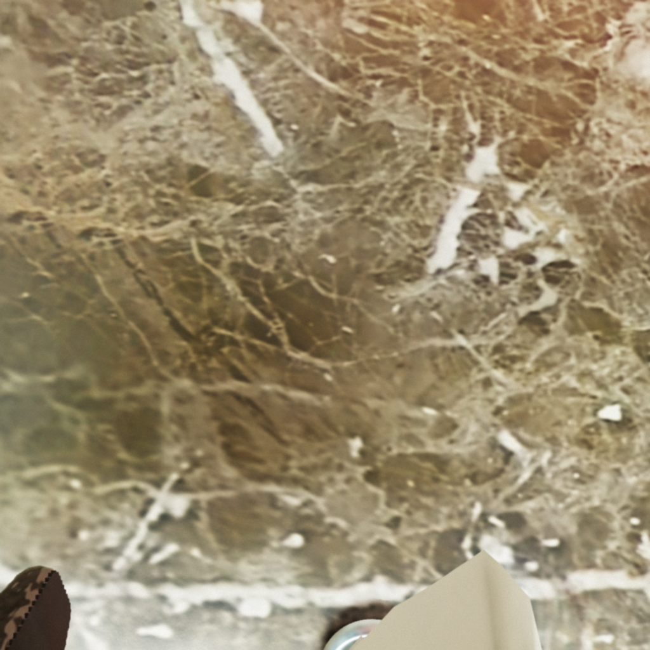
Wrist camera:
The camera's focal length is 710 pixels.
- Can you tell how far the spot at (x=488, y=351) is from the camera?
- The depth is 19.7 centimetres.
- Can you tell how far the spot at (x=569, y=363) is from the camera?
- The depth is 19.7 centimetres.
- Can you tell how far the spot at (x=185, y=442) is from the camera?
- The depth is 19.6 centimetres.
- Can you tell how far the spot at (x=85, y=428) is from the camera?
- The depth is 19.6 centimetres.
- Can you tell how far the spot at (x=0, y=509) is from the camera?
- The depth is 19.5 centimetres.
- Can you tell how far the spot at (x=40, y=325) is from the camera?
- The depth is 19.7 centimetres.
